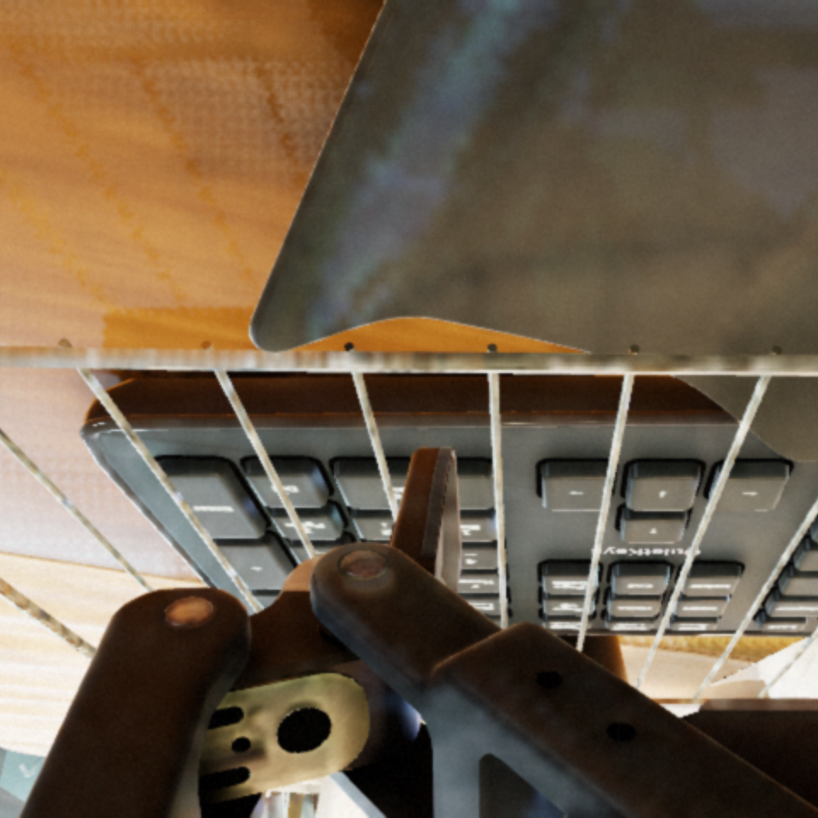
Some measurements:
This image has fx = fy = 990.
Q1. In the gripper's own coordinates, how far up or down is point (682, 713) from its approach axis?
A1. 20.3 cm down.

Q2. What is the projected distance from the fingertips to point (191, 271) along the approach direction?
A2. 1.7 cm.

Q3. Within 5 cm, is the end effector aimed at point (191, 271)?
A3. No.

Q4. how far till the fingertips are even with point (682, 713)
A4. 18.2 cm.

